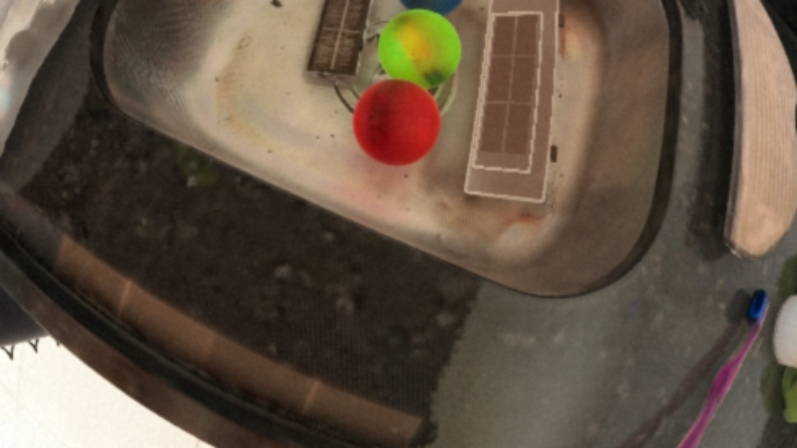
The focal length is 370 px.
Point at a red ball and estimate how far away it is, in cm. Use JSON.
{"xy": [408, 109], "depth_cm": 25.9}
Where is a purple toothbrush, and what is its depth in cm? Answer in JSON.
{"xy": [726, 380], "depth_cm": 15.3}
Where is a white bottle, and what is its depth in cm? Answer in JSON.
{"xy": [792, 327], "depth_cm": 15.7}
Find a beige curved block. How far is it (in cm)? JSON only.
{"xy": [773, 161], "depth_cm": 17.1}
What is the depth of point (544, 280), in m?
0.215
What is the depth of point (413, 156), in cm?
27.9
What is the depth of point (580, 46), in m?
0.339
